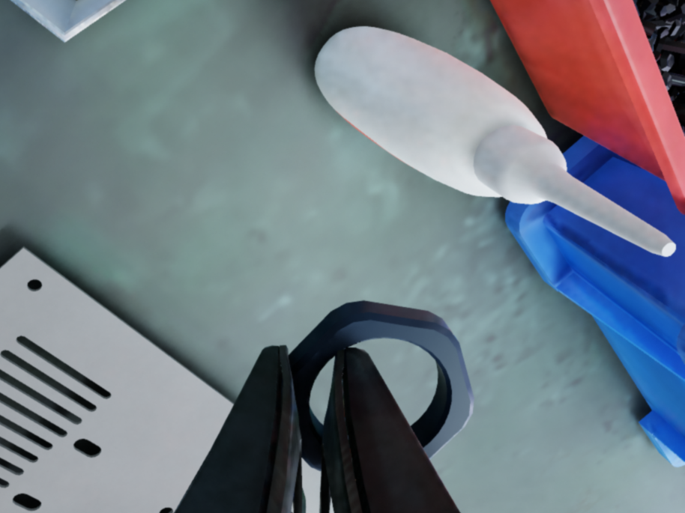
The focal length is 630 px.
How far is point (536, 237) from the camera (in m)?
0.215
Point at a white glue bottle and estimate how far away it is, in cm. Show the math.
Location: (437, 90)
Edge pixels: (395, 157), (455, 57)
Size in pixels = √((455 - 395)² + (157 - 57)²) = 117 px
True size ≈ 2.5 cm
Distance = focal length × true size / size in pixels = 630 × 2.5 / 117 = 13.5 cm
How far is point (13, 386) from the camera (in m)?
0.179
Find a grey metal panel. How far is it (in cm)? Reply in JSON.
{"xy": [154, 415], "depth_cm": 19.9}
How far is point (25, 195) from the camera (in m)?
0.168
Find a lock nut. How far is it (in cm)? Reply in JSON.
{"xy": [364, 320], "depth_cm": 8.3}
